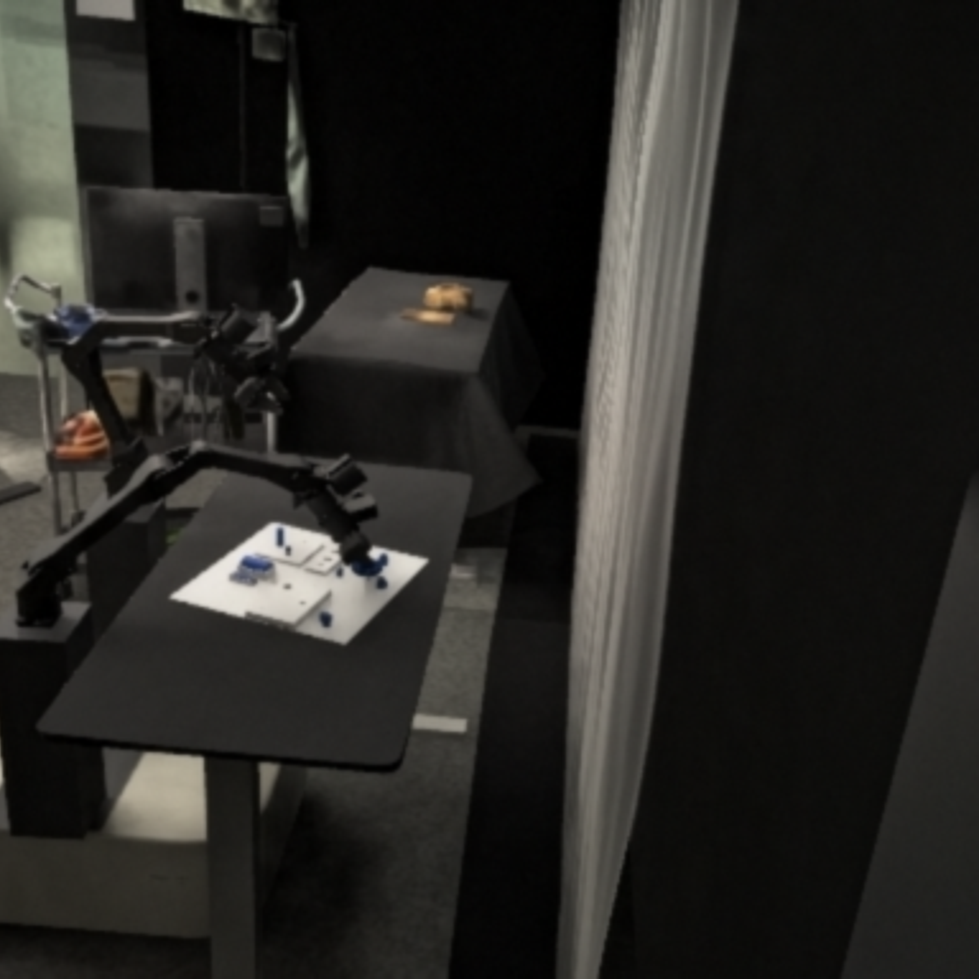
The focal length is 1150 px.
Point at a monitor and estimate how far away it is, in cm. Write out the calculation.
Position in the image: (197, 258)
Edges: (89, 247), (287, 257)
Size in pixels = sqrt((287 - 89)^2 + (257 - 247)^2) = 198 px
Actual size ≈ 55.5 cm
Distance = focal length * actual size / size in pixels = 1150 * 55.5 / 198 = 322.3 cm
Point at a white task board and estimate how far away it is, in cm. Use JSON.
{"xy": [297, 595], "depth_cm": 227.6}
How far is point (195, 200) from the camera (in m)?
3.339
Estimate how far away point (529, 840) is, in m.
2.809
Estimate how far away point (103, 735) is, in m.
1.854
